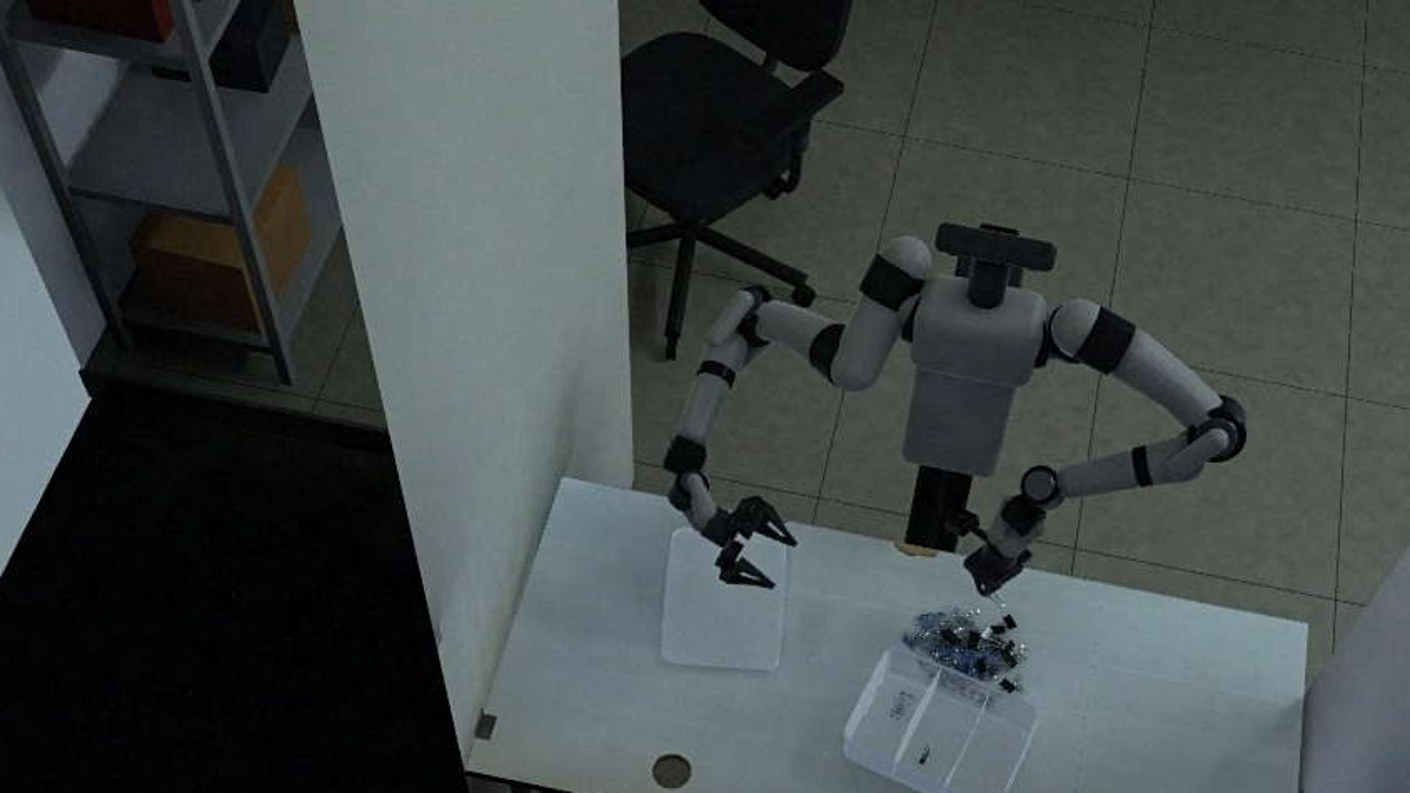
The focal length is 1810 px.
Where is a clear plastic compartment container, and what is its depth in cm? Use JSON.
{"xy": [945, 715], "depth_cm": 304.5}
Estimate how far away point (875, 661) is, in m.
3.093
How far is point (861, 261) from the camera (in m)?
4.558
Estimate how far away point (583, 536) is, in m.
3.191
